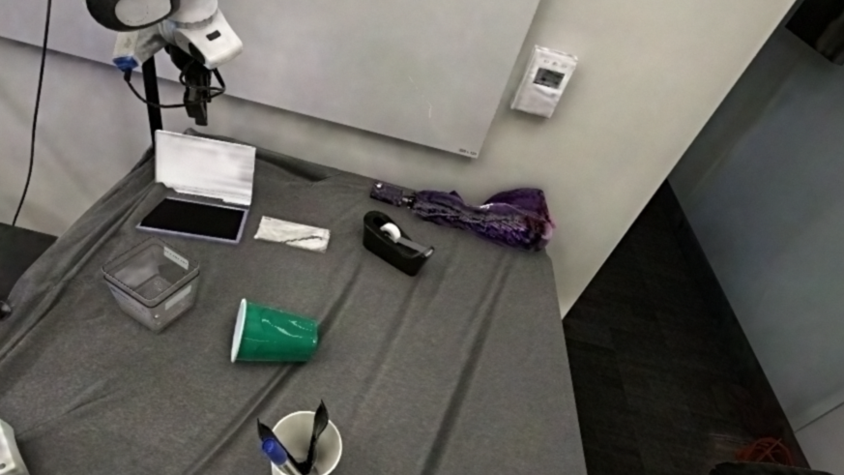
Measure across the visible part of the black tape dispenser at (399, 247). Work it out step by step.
Actual span ≈ 14.7 cm
Edges: (363, 222), (424, 265)
Span in the image = √((424 - 363)² + (265 - 222)²) = 75 px
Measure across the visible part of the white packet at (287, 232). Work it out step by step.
Actual span ≈ 13.9 cm
Edges: (259, 227), (327, 241)
Span in the image = √((327 - 259)² + (241 - 227)²) = 69 px
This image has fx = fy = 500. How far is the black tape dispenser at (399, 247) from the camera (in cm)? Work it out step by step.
Distance from the camera = focal length · actual span / span in the image = 500 · 14.7 / 75 = 98.0 cm
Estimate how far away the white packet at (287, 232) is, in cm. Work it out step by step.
Distance from the camera = focal length · actual span / span in the image = 500 · 13.9 / 69 = 100.7 cm
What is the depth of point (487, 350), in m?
0.91
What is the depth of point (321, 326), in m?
0.87
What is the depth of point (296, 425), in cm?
64.2
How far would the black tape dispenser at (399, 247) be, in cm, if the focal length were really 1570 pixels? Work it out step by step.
Distance from the camera = focal length · actual span / span in the image = 1570 · 14.7 / 75 = 307.7 cm
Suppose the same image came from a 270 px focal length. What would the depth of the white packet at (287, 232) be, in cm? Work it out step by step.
Distance from the camera = focal length · actual span / span in the image = 270 · 13.9 / 69 = 54.4 cm
